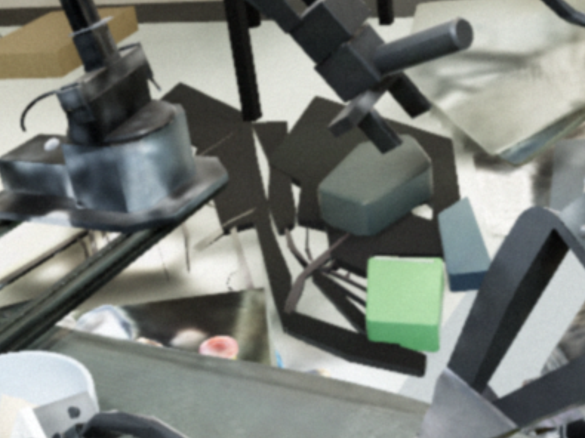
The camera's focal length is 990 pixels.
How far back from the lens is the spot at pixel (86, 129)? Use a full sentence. In this image, the depth of the spot at pixel (86, 129) is roughly 84.6 cm.
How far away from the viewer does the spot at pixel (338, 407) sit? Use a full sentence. The spot at pixel (338, 407) is at a depth of 62.5 cm.
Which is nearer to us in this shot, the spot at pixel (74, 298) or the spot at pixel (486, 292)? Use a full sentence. Measured from the camera, the closer of the spot at pixel (74, 298) and the spot at pixel (486, 292) is the spot at pixel (486, 292).
